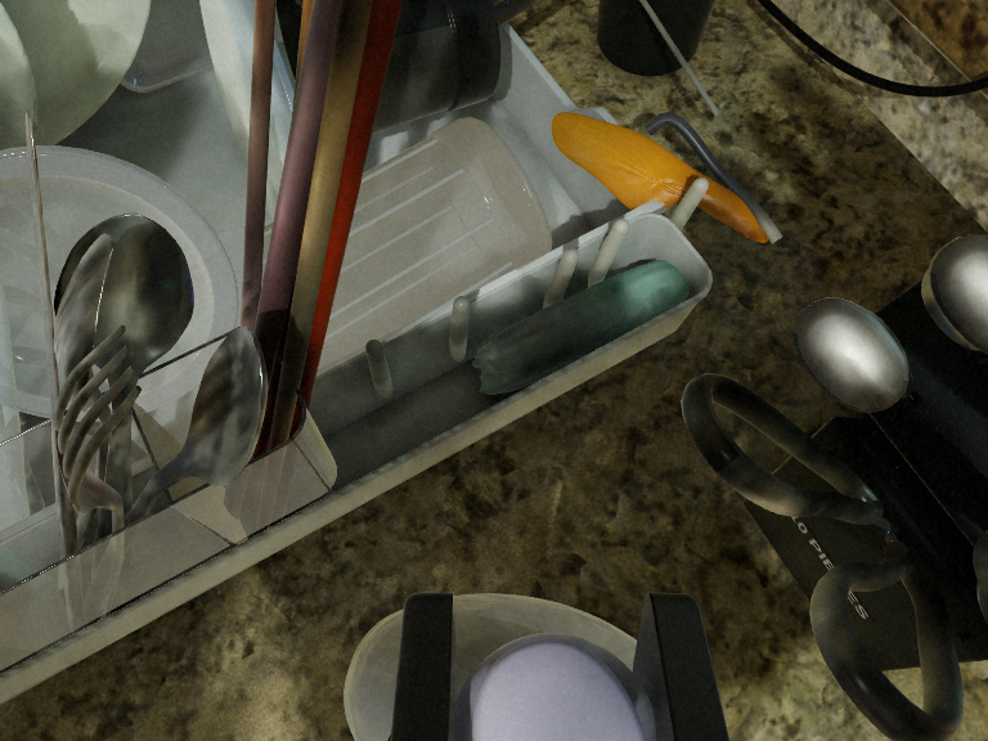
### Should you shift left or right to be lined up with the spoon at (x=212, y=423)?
left

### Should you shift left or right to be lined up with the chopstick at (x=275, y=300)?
left

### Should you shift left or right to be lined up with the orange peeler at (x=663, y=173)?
right

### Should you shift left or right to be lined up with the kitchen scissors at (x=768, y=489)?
right

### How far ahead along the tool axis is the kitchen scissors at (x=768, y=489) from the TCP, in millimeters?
81

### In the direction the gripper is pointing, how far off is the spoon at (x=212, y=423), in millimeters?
117

